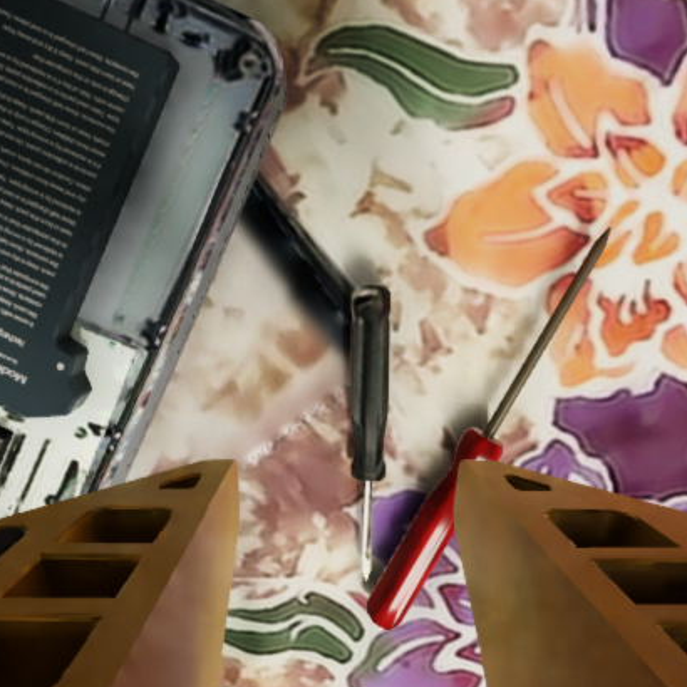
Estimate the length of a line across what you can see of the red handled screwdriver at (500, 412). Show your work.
True size ≈ 11.8 cm
Opposite edges: (377, 626), (609, 226)
Apparent size = √((609 - 377)² + (626 - 226)²) = 462 px
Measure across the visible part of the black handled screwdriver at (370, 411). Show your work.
True size ≈ 6.8 cm
Opposite edges: (370, 285), (370, 539)
Apparent size = 539 - 285 = 254 px
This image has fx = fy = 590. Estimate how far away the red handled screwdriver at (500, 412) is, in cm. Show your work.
Distance from the camera = focal length · true size / apparent size = 590 · 11.8 / 462 = 15.1 cm
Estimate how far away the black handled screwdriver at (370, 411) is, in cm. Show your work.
Distance from the camera = focal length · true size / apparent size = 590 · 6.8 / 254 = 15.8 cm
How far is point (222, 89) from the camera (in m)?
0.132
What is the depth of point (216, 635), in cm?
8.3
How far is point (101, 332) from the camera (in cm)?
13.8
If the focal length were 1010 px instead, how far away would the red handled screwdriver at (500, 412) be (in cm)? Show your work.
Distance from the camera = focal length · true size / apparent size = 1010 · 11.8 / 462 = 25.8 cm
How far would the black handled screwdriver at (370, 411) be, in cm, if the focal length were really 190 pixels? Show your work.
Distance from the camera = focal length · true size / apparent size = 190 · 6.8 / 254 = 5.1 cm
